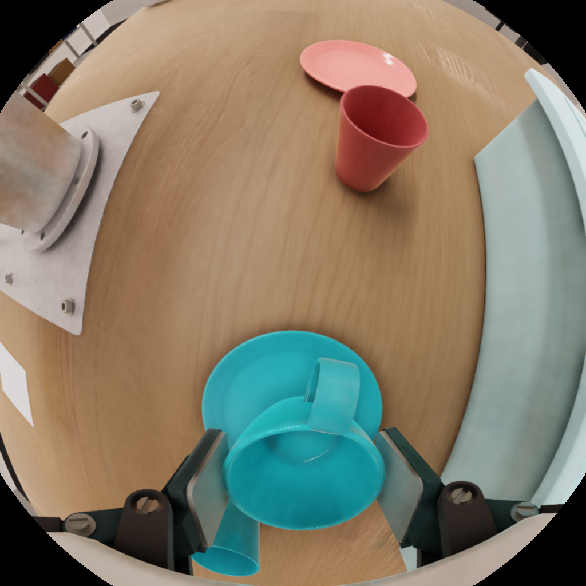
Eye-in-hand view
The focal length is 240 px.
Compare the spot at (374,203) with the red cup located at (367,159): which one is closer to the camera?
A) the spot at (374,203)
B) the red cup located at (367,159)
Answer: B
What's the distance to the teal teacup located at (337,469) from the camera position?
A) 147 millimeters
B) 90 millimeters
Answer: B
Distance from camera: which is greater, the spot at (273,388) or the spot at (302,408)?
A) the spot at (302,408)
B) the spot at (273,388)
Answer: B
Relative to the camera, is the spot at (355,147) nearer than the spot at (177,196)?
A) No
B) Yes
Answer: B
What distance is the spot at (389,416) from the camera at?
A) 66 millimeters
B) 123 millimeters
Answer: B
How far back from the lens is the spot at (472,479)?
A) 86 millimeters
B) 26 millimeters
C) 58 millimeters
D) 39 millimeters
Answer: A
